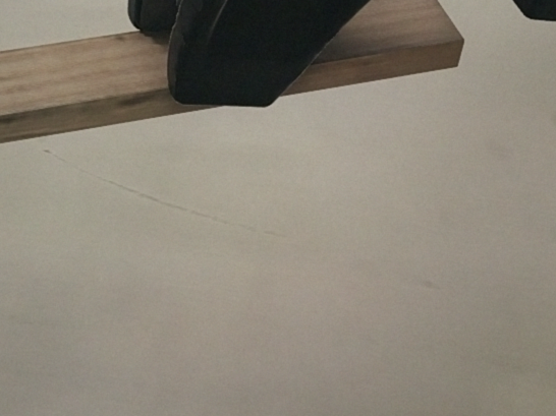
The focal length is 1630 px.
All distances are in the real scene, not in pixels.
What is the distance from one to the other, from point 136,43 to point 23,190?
150 millimetres

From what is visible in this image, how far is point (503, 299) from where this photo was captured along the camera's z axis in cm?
40.6

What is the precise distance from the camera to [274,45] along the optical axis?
296mm

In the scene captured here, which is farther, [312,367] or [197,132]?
[197,132]

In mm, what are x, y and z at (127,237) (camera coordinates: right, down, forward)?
(-40, 8, 431)

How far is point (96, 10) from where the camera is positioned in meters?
0.551

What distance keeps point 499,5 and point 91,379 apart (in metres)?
0.235

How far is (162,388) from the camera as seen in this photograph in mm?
377

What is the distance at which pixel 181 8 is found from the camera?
0.947 ft

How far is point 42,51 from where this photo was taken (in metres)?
0.306

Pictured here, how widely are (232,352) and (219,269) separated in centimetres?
3.6

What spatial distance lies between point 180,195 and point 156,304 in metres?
0.052

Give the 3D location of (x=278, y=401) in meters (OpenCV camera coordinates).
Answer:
(0.000, 0.044, 0.373)

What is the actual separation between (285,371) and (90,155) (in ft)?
0.380

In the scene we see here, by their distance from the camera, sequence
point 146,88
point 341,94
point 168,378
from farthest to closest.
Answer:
point 341,94, point 168,378, point 146,88

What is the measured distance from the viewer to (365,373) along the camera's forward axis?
1.251 feet

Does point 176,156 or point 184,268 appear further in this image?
point 176,156

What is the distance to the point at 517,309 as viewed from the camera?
1.321ft

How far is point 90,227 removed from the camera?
1.430 feet

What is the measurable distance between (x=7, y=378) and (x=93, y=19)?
0.638ft

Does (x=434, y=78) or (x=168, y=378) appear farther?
(x=434, y=78)

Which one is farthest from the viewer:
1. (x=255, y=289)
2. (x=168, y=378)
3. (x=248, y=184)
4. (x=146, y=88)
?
(x=248, y=184)

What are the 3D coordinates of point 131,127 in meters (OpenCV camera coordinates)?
(-0.043, -0.024, 0.482)
